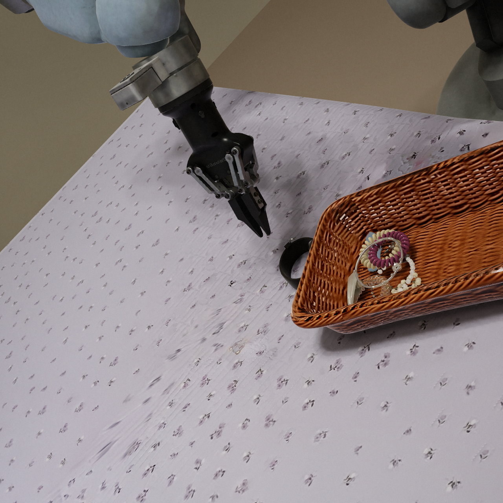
Operator: Not the length, the width: how wide is the thin silver bracelet at pixel (398, 268) (centimeters)?
Robot: 6
Operator: Which one is farther, camera-wise: the thin silver bracelet at pixel (398, 268) or the black wristwatch at pixel (286, 267)?
Robot: black wristwatch
Operator: What is the distance between the camera and the purple coil hair tie at pixel (382, 263) (centimeters)?
Robot: 101
Operator: how far away is the thin silver bracelet at pixel (398, 268) from the purple coil hair tie at pixel (382, 263)
Give it in centimeters.
Robot: 2
